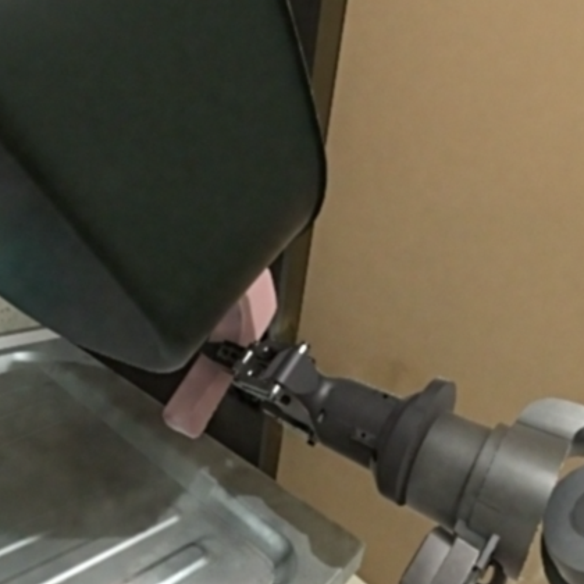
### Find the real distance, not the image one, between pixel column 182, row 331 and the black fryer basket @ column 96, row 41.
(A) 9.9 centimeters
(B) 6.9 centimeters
A

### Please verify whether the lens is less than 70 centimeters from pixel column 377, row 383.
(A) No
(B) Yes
A

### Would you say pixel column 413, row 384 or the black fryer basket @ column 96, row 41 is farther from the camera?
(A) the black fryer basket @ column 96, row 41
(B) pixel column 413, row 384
B

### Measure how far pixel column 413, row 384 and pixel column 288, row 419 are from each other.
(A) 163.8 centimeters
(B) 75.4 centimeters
B

